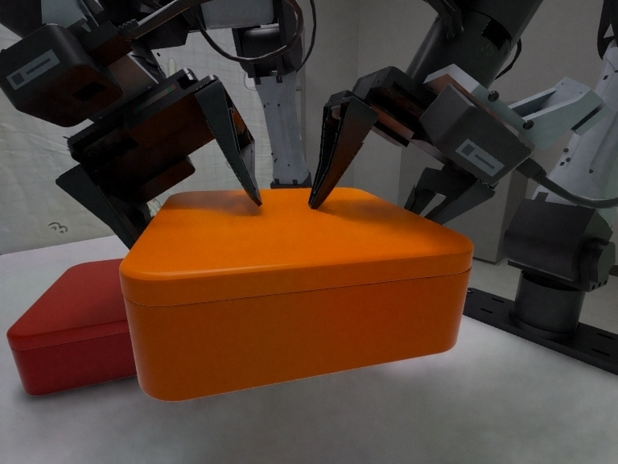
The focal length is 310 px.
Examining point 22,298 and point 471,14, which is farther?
point 22,298

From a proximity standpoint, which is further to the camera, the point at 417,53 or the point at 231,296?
the point at 417,53

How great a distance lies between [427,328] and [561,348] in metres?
0.279

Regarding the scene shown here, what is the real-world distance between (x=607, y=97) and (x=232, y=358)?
0.434 m

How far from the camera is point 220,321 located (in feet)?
0.441

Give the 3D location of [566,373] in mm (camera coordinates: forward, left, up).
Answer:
(310, -256, -141)

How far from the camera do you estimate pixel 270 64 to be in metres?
0.500

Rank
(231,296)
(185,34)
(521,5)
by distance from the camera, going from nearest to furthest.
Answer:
1. (231,296)
2. (521,5)
3. (185,34)

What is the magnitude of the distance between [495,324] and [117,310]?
0.427 meters

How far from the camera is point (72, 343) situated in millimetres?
281

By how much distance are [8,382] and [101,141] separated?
0.888 ft

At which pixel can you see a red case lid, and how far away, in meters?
(59, 308), 0.310 meters

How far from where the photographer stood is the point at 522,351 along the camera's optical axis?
0.342 metres

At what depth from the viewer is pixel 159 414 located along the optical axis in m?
0.267

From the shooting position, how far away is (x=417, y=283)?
0.156m

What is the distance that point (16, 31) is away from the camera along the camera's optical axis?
20.4 cm

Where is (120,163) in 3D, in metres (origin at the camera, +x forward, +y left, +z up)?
(0.229, 0.139, 0.050)

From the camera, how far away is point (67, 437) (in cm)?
24.6

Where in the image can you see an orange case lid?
(294, 241)
